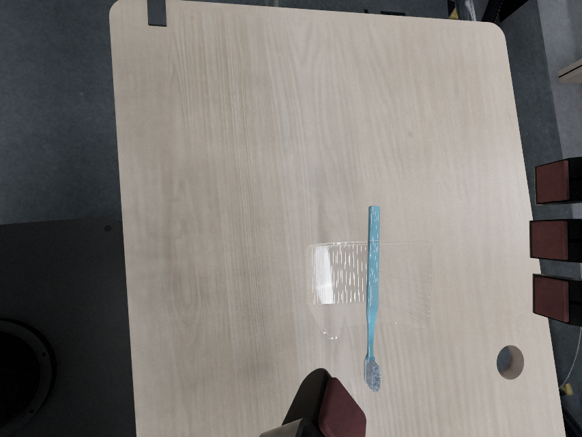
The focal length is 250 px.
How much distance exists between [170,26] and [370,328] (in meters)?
0.438

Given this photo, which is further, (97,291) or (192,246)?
(97,291)

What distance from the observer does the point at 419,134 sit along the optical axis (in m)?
0.375

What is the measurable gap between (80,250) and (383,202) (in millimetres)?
557

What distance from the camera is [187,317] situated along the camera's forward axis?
0.316 m

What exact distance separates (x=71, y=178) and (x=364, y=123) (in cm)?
98.0

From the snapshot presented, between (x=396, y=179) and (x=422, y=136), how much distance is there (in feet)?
0.272

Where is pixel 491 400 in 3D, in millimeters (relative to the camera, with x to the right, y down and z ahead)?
(299, 270, 359)

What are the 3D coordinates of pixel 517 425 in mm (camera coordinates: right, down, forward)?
(342, 312, 362)

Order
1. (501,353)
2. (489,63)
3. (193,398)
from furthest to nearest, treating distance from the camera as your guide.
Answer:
1. (501,353)
2. (489,63)
3. (193,398)

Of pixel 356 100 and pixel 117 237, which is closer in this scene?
pixel 356 100

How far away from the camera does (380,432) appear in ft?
1.100

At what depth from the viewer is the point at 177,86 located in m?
0.334

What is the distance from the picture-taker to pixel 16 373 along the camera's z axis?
0.435 meters

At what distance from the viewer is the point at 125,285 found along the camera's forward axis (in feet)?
1.682

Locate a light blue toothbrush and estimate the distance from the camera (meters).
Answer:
(372, 258), 0.248 meters

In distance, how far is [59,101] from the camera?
0.898 meters

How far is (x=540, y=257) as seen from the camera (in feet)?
0.514
